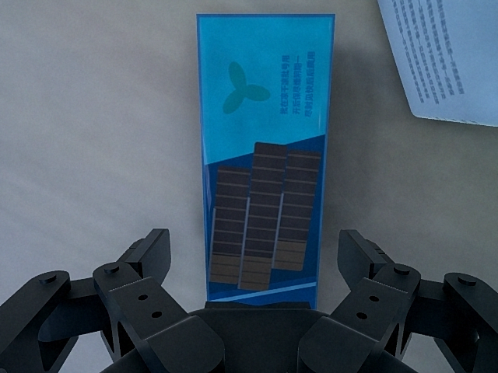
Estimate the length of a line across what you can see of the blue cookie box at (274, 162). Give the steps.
Physical size ≈ 5.3 cm
Edge pixels: (201, 162), (326, 162)
Size in pixels = 326 − 201 = 125 px
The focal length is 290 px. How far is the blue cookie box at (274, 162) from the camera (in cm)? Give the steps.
Distance = focal length × physical size / size in pixels = 290 × 5.3 / 125 = 12.3 cm
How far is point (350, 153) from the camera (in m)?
0.165
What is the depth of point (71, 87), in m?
0.157
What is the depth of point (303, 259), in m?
0.134
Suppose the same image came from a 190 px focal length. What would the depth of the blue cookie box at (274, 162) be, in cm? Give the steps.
Distance = focal length × physical size / size in pixels = 190 × 5.3 / 125 = 8.1 cm
